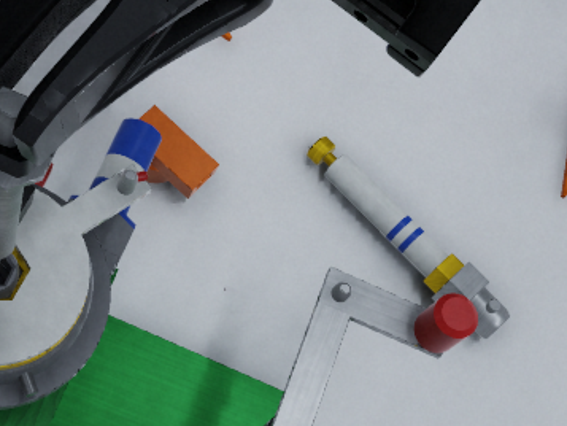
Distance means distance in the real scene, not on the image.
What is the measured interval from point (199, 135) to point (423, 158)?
103 millimetres

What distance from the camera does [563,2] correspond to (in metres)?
0.634

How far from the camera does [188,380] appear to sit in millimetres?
505

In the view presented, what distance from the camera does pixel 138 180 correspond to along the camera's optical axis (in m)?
0.416

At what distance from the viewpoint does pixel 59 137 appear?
0.294 m

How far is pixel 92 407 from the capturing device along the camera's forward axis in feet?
1.613

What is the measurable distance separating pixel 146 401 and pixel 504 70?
238 mm

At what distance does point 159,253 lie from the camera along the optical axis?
533 mm

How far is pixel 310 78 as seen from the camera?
0.582 meters

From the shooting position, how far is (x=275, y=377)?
527 millimetres

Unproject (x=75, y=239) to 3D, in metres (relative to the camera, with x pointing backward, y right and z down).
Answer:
(-0.410, -0.067, 0.008)

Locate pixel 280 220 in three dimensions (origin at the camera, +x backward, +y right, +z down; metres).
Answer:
(-0.553, -0.001, 0.003)
